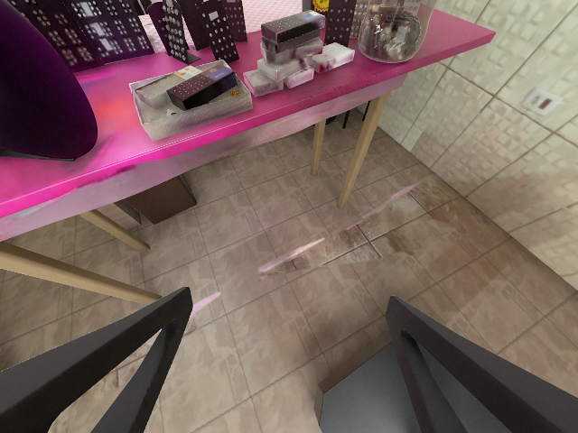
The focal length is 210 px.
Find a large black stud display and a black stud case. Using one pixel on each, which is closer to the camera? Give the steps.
Large black stud display: at (107, 35), depth ≈ 46.2 cm
Black stud case: at (304, 25), depth ≈ 37.2 cm
Comparison: 37.2 < 46.2
Closer to the camera: black stud case
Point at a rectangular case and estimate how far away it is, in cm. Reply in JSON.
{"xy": [160, 98], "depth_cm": 35.3}
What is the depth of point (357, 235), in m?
1.367
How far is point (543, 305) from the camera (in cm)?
114.0
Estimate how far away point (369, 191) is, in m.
1.550
